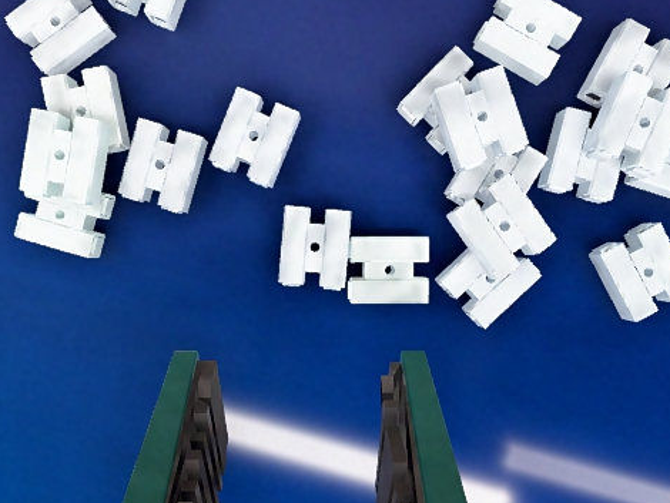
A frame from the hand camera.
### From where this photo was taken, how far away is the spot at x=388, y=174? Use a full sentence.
The camera sees the spot at x=388, y=174 at a depth of 157 mm.

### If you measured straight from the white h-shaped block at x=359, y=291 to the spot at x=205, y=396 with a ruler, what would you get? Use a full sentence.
distance from the white h-shaped block at x=359, y=291 to the spot at x=205, y=396 is roughly 66 mm

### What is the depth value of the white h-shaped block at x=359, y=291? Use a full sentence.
The z-distance from the camera to the white h-shaped block at x=359, y=291 is 148 mm.

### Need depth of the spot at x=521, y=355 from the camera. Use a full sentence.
Measured from the camera, the spot at x=521, y=355 is 157 mm away.

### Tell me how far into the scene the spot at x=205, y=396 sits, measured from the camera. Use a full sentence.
The spot at x=205, y=396 has a depth from the camera of 90 mm.

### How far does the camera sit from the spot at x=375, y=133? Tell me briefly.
The depth at the spot at x=375, y=133 is 156 mm.

